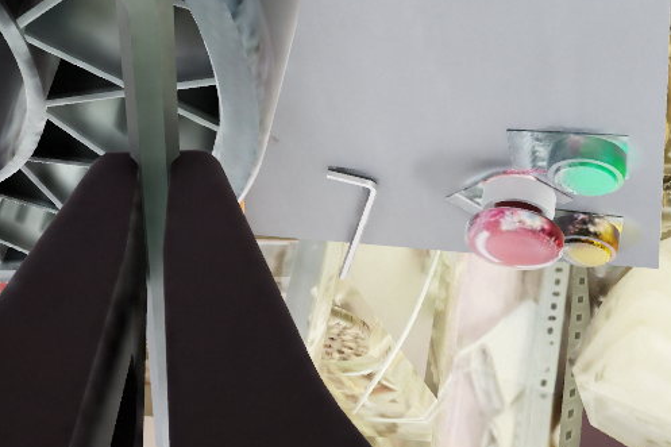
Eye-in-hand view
Q: Find the real distance, not the image one, between the red button at column 516, row 247 and the green button at column 582, row 176.
A: 4.4 centimeters.
Q: Wider than 2 centimeters? I mean the red button at column 516, row 247.
A: Yep.
